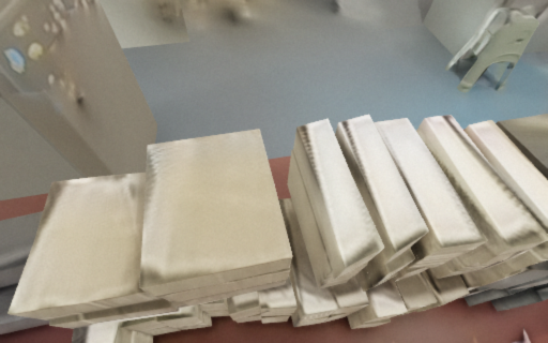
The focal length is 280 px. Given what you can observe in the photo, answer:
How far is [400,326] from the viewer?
0.356 m

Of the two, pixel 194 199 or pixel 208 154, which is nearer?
pixel 194 199

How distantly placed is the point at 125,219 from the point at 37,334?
252mm

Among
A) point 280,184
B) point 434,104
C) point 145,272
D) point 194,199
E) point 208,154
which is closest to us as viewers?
point 145,272

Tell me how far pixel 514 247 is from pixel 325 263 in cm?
13.5

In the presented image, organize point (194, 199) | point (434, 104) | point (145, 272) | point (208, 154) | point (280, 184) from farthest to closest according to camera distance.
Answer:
point (434, 104), point (280, 184), point (208, 154), point (194, 199), point (145, 272)

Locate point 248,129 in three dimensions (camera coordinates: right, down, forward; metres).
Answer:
(-0.141, -0.238, 1.560)

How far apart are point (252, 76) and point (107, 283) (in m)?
1.752

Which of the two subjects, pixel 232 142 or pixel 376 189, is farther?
pixel 232 142

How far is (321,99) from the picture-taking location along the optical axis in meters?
1.710

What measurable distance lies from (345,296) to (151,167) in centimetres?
22.2

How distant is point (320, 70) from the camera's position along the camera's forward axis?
1.869 metres

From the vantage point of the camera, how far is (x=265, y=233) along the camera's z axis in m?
0.210

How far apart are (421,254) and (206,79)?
1.784 meters

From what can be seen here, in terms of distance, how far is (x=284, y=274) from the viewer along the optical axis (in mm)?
237

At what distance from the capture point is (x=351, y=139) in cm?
25.3

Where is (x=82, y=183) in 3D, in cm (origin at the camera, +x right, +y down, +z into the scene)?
(-17.4, 1.1, 25.2)

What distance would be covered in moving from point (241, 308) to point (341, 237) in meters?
0.136

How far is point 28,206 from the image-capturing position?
439 mm

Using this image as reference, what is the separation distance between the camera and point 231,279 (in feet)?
0.708

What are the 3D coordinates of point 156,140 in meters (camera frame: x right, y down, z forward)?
(-0.633, -0.165, 1.498)

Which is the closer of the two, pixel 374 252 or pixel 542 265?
pixel 374 252

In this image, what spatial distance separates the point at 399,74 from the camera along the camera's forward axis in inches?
73.28
